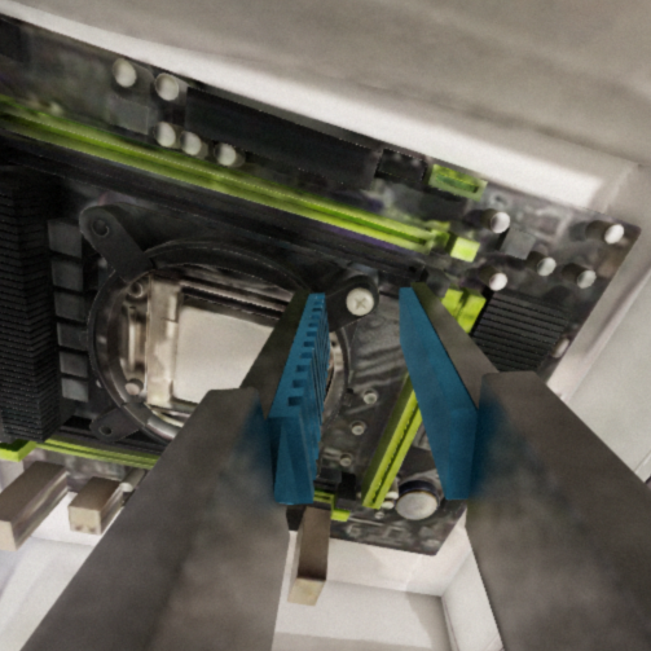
<question>In this picture, how far from the camera is the spot at <214, 83>, in millimetres?</question>
<answer>98 millimetres</answer>
<question>More than 77 millimetres between the camera and the spot at <14, 448>?</question>
<answer>yep</answer>
<question>What's the depth of the black round cooler mounting bracket near <132, 260> in this frame, in millimetres?</question>
<answer>105 millimetres</answer>
